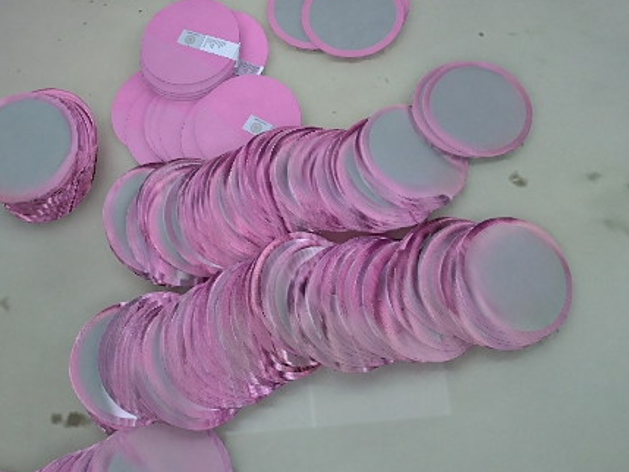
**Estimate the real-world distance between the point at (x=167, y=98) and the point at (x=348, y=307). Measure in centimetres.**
45.4 centimeters.

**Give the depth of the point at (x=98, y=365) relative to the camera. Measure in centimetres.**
78.5 centimeters.

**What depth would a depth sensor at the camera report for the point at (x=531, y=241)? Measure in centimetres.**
85.5 centimeters.

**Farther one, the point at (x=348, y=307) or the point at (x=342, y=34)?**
The point at (x=342, y=34).

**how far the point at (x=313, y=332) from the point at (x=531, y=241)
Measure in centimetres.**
32.8 centimeters.

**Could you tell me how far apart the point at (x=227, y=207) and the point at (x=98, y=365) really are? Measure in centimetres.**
25.9 centimeters.

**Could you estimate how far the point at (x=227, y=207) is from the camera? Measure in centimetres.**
81.9 centimeters.

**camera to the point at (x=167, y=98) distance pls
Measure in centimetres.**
97.0 centimeters.

